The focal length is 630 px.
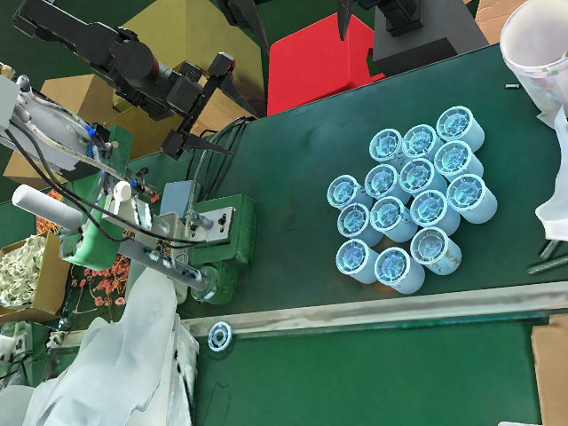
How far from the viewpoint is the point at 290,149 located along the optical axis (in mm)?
1174

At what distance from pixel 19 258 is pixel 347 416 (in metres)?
0.93

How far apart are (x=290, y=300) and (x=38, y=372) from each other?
66.2 cm

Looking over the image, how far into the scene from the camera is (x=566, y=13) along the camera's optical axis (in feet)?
2.71

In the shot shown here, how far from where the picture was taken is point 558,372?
0.74 meters

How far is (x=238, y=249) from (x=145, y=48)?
1.225 ft

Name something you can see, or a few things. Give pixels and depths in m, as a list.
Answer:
- green pneumatic press [224, 260]: 1.099 m
- light blue cylinder [468, 186]: 0.871 m

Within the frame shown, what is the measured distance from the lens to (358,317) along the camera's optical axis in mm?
939

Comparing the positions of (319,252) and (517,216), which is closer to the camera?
(517,216)

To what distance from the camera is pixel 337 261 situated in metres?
0.94

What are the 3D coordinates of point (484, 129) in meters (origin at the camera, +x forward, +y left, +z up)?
(0.942, -0.300, 0.126)

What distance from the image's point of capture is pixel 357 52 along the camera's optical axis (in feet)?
5.23

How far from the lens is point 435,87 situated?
3.369 ft

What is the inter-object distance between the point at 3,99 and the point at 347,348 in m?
0.58

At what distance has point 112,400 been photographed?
1067 mm

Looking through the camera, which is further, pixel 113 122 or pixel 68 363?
pixel 113 122

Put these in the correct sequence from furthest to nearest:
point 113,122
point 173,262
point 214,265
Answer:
point 113,122, point 214,265, point 173,262

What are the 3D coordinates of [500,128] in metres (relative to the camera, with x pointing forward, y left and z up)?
(0.926, -0.320, 0.125)
